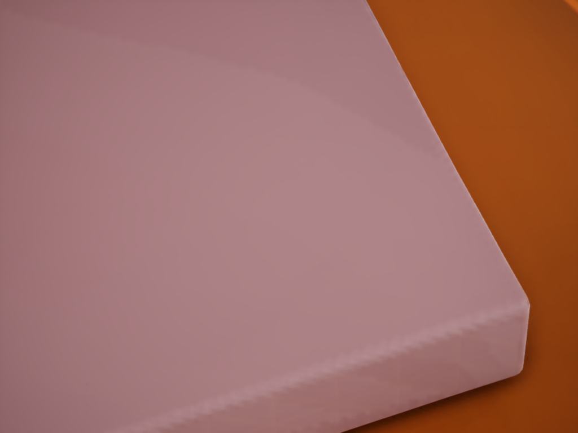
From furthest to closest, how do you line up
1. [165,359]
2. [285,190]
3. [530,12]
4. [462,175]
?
[530,12]
[462,175]
[285,190]
[165,359]

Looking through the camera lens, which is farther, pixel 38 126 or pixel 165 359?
pixel 38 126

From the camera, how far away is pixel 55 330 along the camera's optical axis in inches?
19.50

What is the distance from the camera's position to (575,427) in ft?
1.729

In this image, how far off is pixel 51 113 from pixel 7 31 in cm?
4.1

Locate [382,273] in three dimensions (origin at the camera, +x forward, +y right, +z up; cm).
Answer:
(50.3, 2.8, -1.7)

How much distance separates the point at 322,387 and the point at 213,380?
33 millimetres

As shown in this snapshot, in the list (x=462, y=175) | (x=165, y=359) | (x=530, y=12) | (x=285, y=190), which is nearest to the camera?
(x=165, y=359)

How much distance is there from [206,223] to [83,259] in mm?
39

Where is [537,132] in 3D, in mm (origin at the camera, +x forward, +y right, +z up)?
(596, 89, 30)

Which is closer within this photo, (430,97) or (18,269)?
(18,269)

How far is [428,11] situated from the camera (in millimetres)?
630

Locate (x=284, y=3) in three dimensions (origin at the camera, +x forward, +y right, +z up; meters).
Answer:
(0.568, -0.002, 0.073)

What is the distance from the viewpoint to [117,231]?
0.516 meters

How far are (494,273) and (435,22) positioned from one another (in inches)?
6.03

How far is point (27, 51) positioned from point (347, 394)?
0.163 m

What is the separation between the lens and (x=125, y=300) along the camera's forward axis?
1.643 feet

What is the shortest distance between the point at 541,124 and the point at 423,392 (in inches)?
5.12

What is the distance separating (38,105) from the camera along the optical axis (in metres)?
0.546

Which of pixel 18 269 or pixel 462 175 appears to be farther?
pixel 462 175

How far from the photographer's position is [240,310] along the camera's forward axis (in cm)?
49.7

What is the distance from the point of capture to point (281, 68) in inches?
21.70

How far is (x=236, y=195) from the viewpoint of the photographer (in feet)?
1.713
